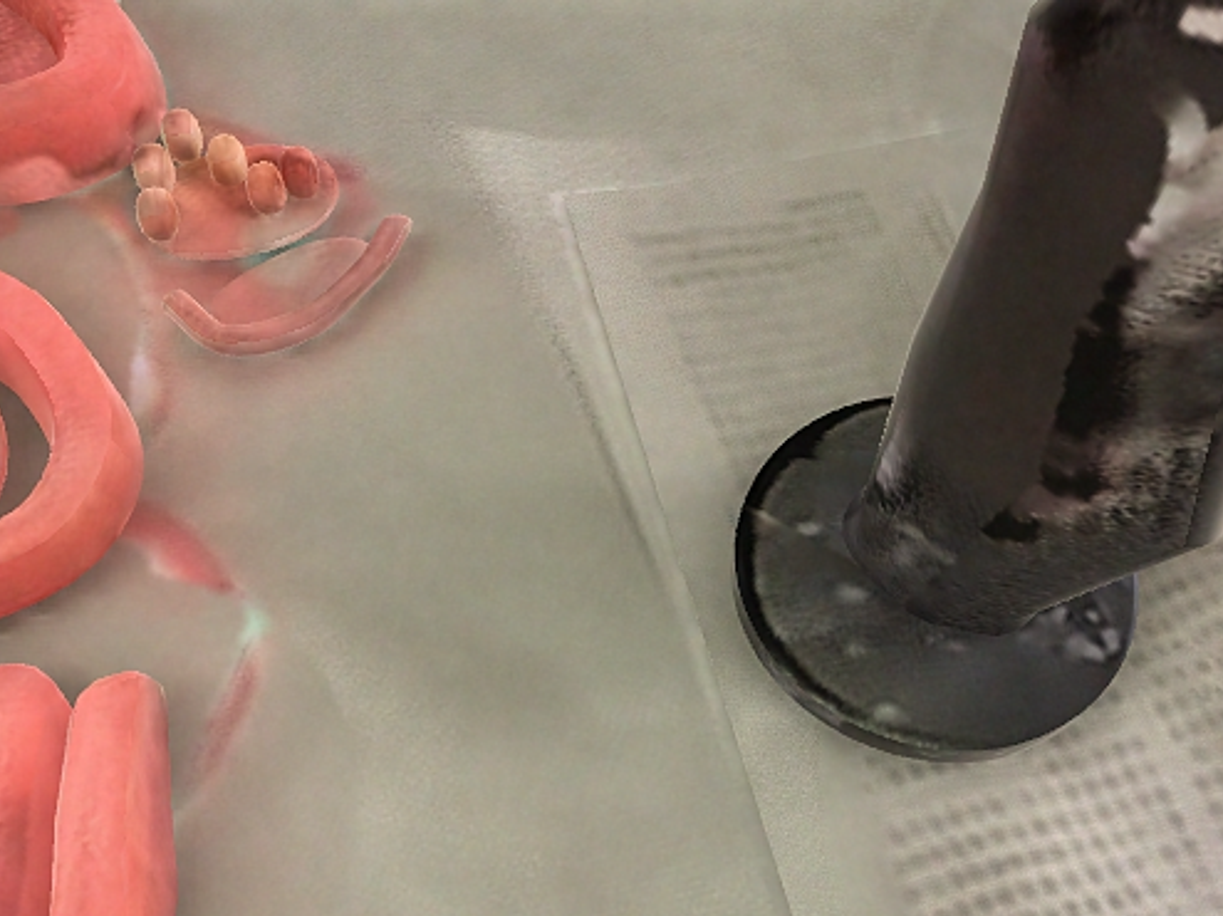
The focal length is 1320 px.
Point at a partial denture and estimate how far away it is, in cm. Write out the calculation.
Location: (273, 179)
Endpoints: (133, 168), (318, 227)
Size in pixels = sqrt((318 - 133)^2 + (227 - 168)^2) = 194 px
Actual size ≈ 3.4 cm
Distance = focal length * actual size / size in pixels = 1320 * 3.4 / 194 = 23.1 cm
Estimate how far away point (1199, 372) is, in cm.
13.5
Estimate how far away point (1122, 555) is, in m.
0.162
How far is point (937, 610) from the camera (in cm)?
19.0
